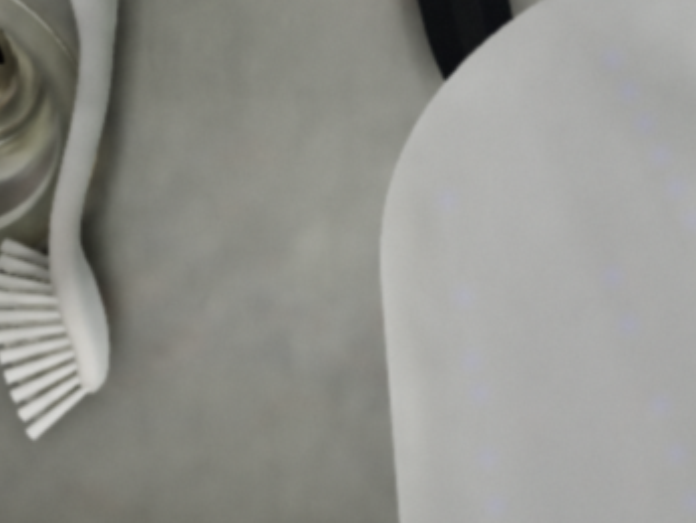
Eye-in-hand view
For the log: distance between pixel (13, 1) and pixel (226, 332)? Report lengths in centimetres. Return JSON. -> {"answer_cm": 13.8}
Please report the distance between the lens and pixel (226, 332). Report lengths in centimetres. Return JSON. -> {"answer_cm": 42.6}
Depth to the white dish brush at pixel (53, 312), please. Report lengths in centimetres. Return JSON. -> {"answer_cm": 39.0}
Tell which is farther away: pixel (167, 264) or pixel (93, 41). Return JSON. -> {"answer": "pixel (167, 264)"}
Could you estimate how far pixel (435, 457) is from the camera? Report lengths in centimetres. Return JSON. -> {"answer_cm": 10.9}
Depth estimate for pixel (598, 493), please. Report lengths in centimetres. Return JSON. -> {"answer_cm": 8.4}
Of pixel (13, 1) and pixel (511, 196), which one is farther from the camera? Return JSON. -> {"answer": "pixel (13, 1)"}
Pixel (511, 196) and the white dish brush at pixel (53, 312): distance? Report lengths in centimetres. Return JSON. -> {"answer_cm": 29.4}
